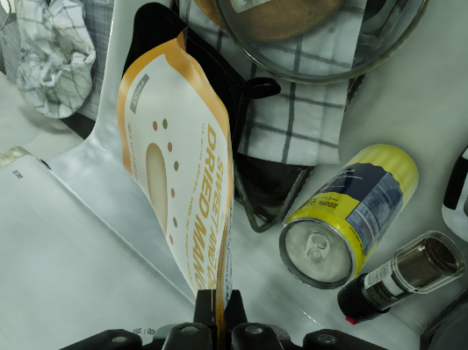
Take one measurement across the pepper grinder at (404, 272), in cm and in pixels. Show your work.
Actual size ≈ 12.2 cm
Opposite edges: (338, 306), (457, 247)
Size in pixels = √((457 - 338)² + (306 - 247)²) = 133 px
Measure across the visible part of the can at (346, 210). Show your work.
Actual size ≈ 5.4 cm
Opposite edges: (322, 186), (379, 243)
Size in pixels = √((379 - 322)² + (243 - 186)²) = 81 px
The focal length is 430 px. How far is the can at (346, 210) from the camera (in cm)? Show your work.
Distance = focal length × actual size / size in pixels = 430 × 5.4 / 81 = 28.7 cm
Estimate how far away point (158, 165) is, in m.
0.235
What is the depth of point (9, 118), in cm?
95.8
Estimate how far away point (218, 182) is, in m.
0.166
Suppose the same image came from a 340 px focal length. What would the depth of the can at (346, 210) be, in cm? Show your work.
Distance = focal length × actual size / size in pixels = 340 × 5.4 / 81 = 22.7 cm
